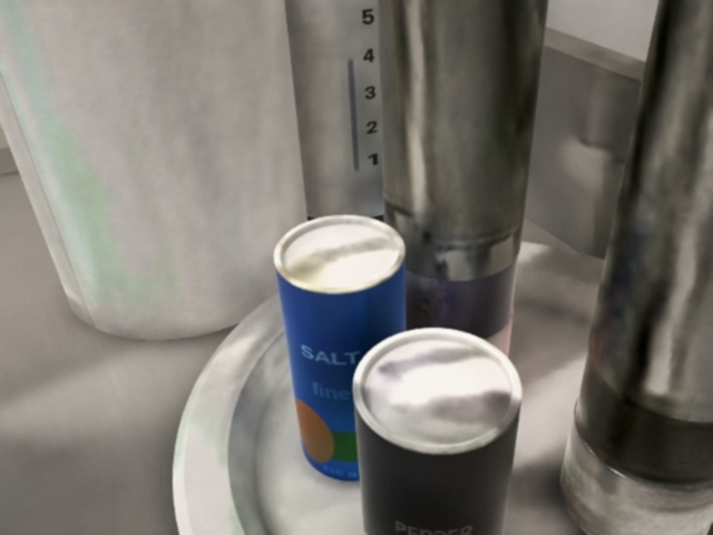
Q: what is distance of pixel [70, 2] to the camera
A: Roughly 23.2 centimeters from the viewpoint.
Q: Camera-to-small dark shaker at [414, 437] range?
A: Somewhere near 15.9 centimeters.
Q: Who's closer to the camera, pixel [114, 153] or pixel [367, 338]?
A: I'd say pixel [367, 338].
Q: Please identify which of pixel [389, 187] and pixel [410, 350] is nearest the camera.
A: Pixel [410, 350] sits closer.
